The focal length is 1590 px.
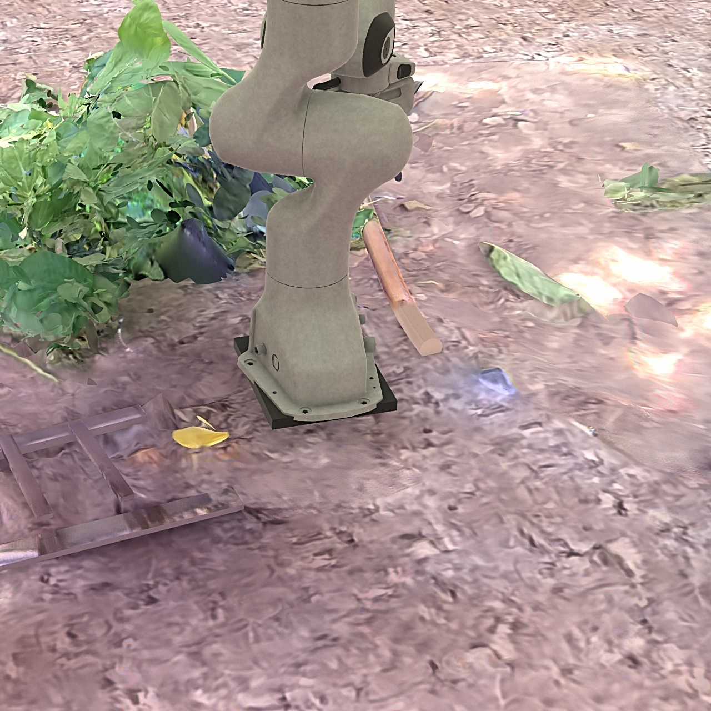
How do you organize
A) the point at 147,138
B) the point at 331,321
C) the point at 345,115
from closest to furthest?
the point at 345,115, the point at 331,321, the point at 147,138

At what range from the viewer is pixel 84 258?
2396 millimetres

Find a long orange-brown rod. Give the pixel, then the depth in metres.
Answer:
(373, 248), 2.466 metres

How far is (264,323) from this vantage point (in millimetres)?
2098

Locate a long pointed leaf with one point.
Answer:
(560, 294)

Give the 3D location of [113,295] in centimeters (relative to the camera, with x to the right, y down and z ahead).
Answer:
(-35.8, -8.8, 234.5)

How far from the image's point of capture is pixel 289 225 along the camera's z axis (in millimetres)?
2015

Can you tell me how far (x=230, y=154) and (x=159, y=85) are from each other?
559mm

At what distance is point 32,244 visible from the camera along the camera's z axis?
2458 millimetres

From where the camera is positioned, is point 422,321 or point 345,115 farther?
point 422,321

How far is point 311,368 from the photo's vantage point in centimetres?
204.0

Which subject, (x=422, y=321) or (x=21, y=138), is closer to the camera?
(x=422, y=321)

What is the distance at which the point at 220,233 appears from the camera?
2477 mm

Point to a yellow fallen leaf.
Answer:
(184,435)

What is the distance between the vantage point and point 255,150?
1959 mm

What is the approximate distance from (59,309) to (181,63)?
48.1cm

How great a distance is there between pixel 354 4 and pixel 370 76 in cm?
45.3

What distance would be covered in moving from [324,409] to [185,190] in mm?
571

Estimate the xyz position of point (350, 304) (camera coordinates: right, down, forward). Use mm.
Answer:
(-6, -67, 2099)

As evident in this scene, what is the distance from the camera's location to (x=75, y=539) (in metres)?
1.910
